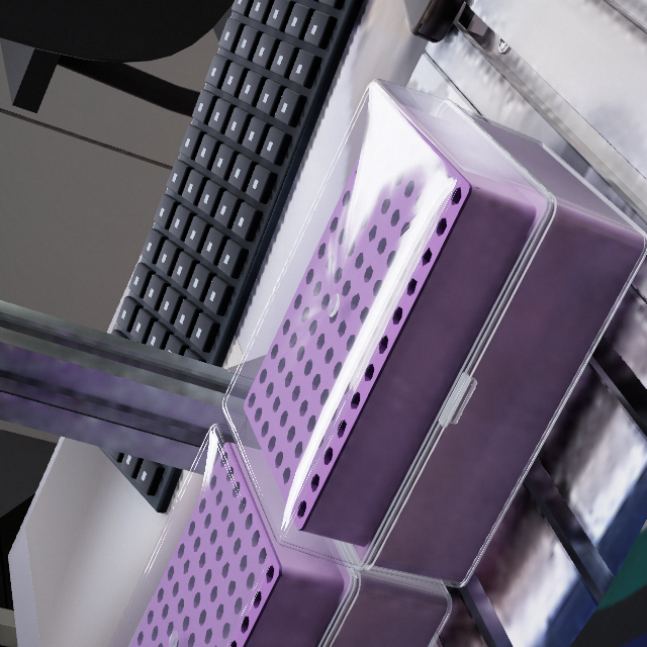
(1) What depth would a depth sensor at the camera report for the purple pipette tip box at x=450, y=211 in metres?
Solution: Maybe 0.389 m.
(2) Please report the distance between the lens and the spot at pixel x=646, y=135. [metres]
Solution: I'd estimate 0.428 m.
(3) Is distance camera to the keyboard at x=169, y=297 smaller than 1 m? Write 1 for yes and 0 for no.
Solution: 1
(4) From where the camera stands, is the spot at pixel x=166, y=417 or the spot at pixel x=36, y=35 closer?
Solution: That would be the spot at pixel x=166, y=417.
